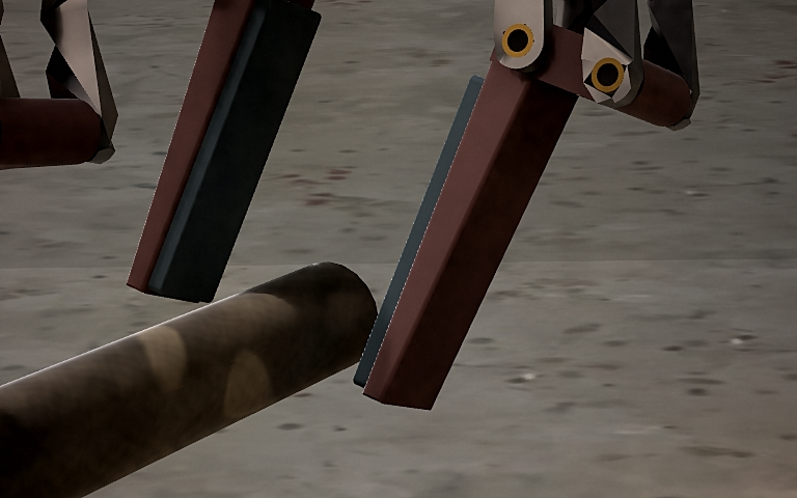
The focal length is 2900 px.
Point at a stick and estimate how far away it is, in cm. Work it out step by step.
Pixel: (262, 343)
Edges: (158, 324), (203, 438)
Span in pixels = sqrt((203 - 158)^2 + (438 - 324)^2) = 123 px
True span ≈ 2.2 cm
Distance = focal length * true span / span in pixels = 2900 * 2.2 / 123 = 51.9 cm
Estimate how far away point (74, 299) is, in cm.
183.4
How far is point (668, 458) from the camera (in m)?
1.50
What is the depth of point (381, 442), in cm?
153.7
